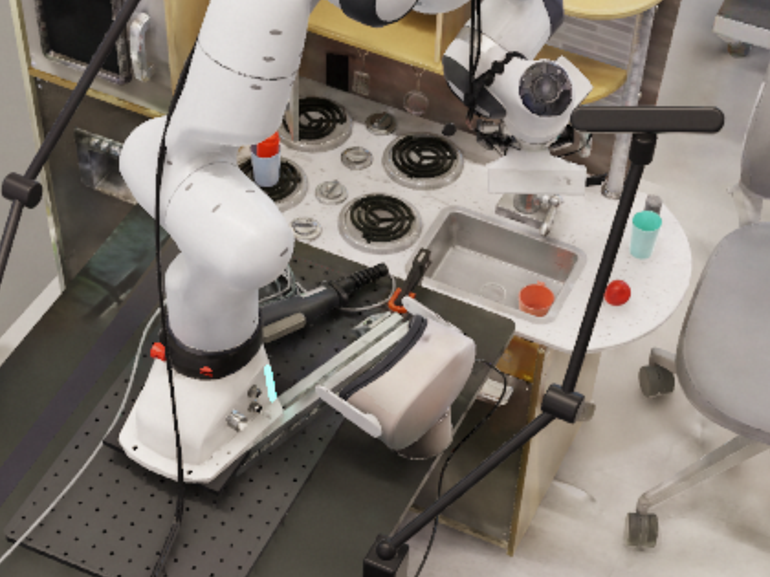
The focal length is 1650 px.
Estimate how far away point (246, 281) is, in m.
1.829
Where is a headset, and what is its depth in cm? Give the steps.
Position in the image: (426, 383)
Edges: (356, 424), (452, 326)
Size in pixels = sqrt((452 - 356)^2 + (424 - 326)^2) = 137 px
Actual size ≈ 18.3 cm
Depth = focal length * actual size / size in pixels = 1650 * 18.3 / 137 = 220.4 cm
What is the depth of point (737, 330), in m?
2.649
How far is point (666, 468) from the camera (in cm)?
307.8
